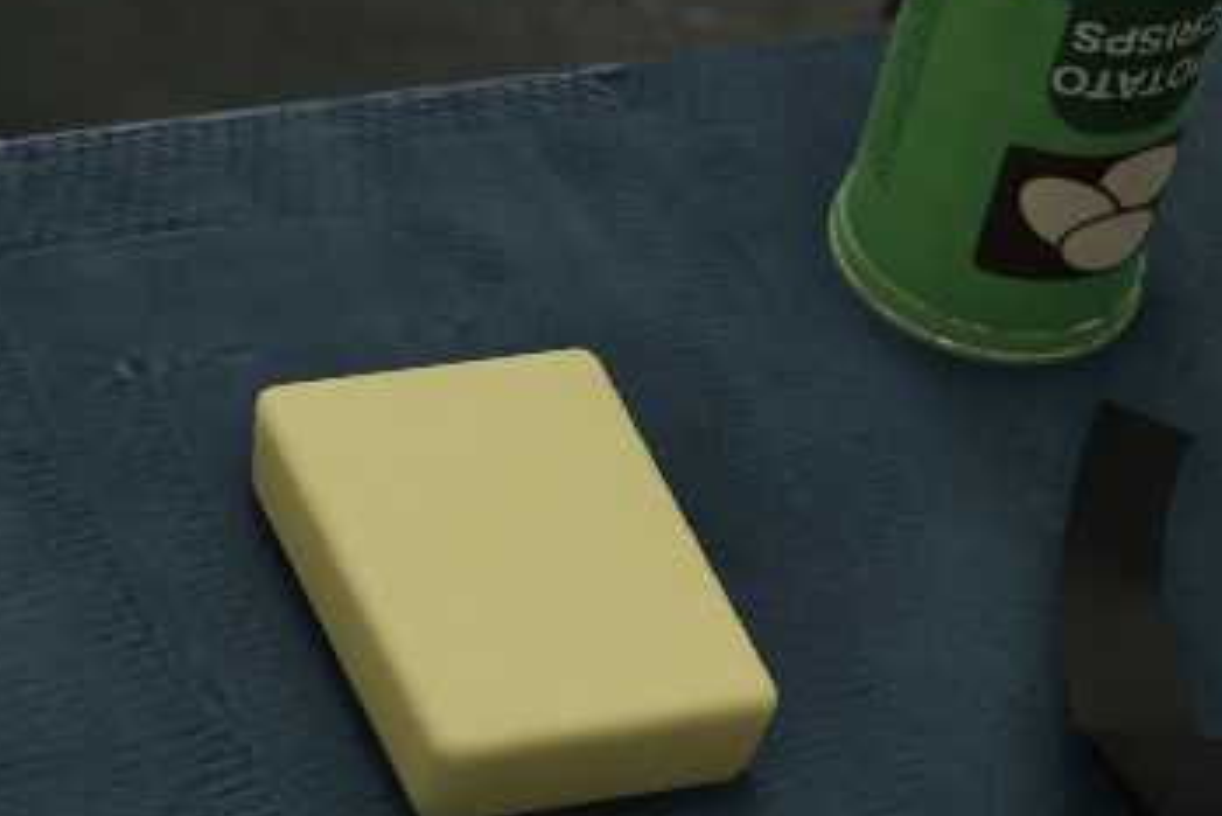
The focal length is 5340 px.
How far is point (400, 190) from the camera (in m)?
1.16
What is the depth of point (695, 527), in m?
1.10
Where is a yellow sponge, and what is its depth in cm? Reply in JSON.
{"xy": [512, 604], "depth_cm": 103.8}
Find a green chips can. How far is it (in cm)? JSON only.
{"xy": [996, 176], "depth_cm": 112.6}
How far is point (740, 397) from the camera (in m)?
1.13
